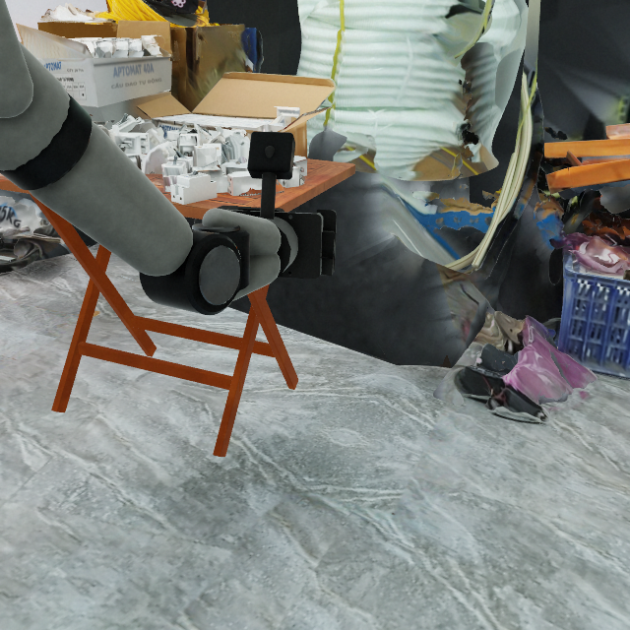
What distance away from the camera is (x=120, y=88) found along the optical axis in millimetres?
1382

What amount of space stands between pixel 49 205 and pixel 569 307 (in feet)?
4.981

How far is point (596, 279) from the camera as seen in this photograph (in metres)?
1.677

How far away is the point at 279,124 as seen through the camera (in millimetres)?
1448

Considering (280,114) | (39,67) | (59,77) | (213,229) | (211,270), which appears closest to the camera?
(39,67)

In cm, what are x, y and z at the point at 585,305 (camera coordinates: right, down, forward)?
(66.0, -2.3, 171.8)

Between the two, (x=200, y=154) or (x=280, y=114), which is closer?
(x=200, y=154)

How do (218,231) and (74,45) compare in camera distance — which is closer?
(218,231)

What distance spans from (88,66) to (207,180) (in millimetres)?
368

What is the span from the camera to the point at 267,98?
5.038ft

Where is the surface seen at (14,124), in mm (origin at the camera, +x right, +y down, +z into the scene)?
(-165, -105, 387)

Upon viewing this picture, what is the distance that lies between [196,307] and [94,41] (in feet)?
3.521

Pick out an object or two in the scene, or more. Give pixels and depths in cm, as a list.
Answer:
- white circuit breaker (200, 182): 114.5 cm

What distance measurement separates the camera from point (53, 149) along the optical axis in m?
0.410

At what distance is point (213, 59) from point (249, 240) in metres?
1.212

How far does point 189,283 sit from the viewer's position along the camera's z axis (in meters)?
0.521

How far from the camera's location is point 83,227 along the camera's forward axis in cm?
46.7

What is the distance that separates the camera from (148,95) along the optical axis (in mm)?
1488
